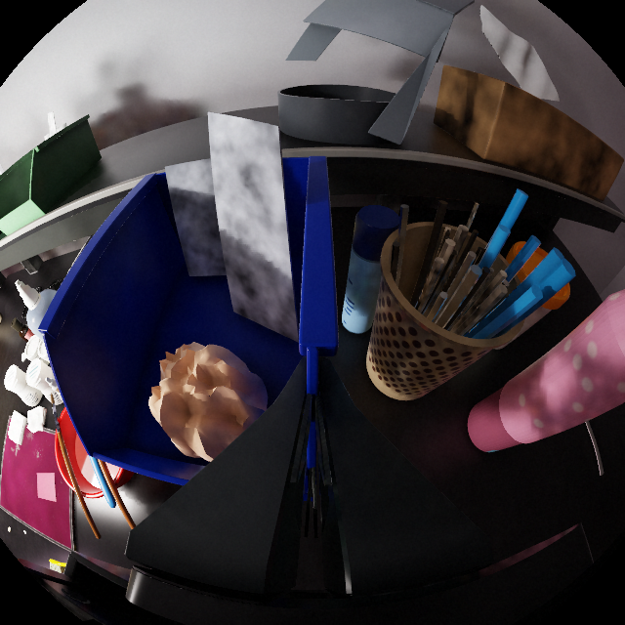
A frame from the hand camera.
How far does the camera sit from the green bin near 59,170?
18.5 cm
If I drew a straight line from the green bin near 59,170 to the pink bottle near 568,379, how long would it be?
52.4 cm
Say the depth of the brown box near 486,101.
16.9 cm
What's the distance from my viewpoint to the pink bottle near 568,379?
10.5 cm
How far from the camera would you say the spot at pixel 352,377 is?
26.7 cm
